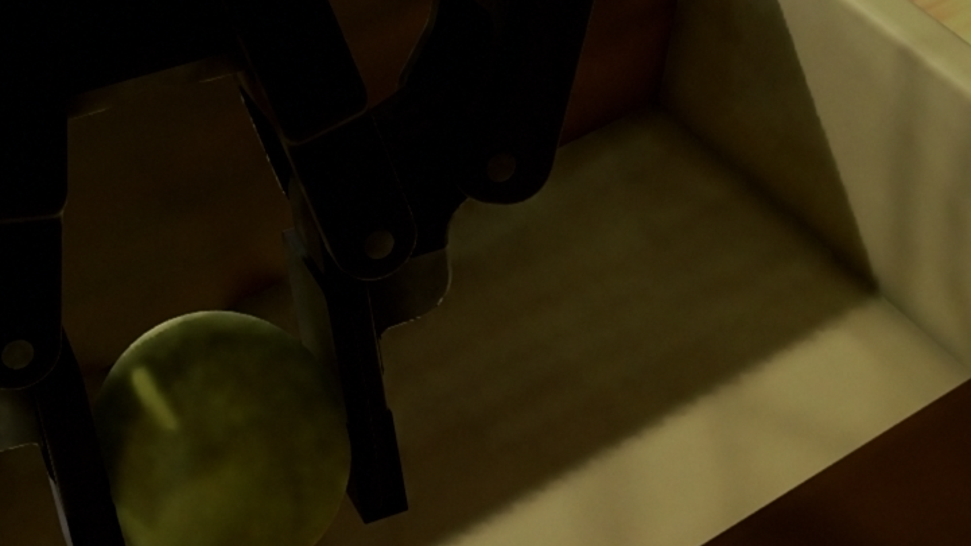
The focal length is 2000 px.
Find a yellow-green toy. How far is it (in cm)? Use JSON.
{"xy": [245, 463], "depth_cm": 26.1}
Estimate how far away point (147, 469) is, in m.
0.263
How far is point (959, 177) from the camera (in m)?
0.423
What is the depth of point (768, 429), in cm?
42.9
